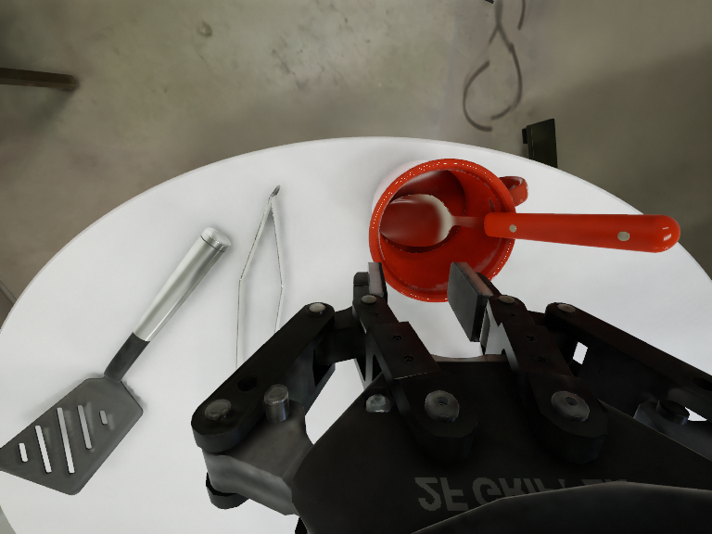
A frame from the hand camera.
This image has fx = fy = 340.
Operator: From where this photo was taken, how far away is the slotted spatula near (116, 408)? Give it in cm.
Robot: 34 cm.
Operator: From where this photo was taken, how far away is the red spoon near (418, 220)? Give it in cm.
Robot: 27 cm.
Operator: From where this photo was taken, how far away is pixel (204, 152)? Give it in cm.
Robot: 96 cm.
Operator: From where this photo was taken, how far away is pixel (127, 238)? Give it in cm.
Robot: 29 cm.
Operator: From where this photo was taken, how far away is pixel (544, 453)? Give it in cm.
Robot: 7 cm.
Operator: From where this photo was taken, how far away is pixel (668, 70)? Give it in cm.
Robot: 90 cm.
